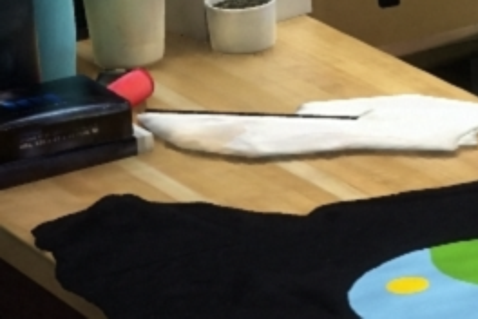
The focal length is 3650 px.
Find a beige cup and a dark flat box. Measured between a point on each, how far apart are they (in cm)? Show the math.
Beige cup: pixel (122, 29), depth ~ 416.4 cm
Dark flat box: pixel (104, 154), depth ~ 387.0 cm
Gap in the image plane ~ 13.1 cm
Depth gap = 416.4 - 387.0 = 29.4 cm
Straight-line distance = sqrt(gap in the image plane**2 + depth gap**2) = sqrt(13.1**2 + 29.4**2) = 32.2 cm
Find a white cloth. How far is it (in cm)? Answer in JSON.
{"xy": [435, 133], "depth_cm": 389.3}
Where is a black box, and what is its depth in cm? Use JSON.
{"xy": [84, 102], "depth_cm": 389.0}
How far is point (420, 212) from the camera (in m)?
3.669
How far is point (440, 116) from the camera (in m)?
3.944
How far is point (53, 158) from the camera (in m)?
3.836
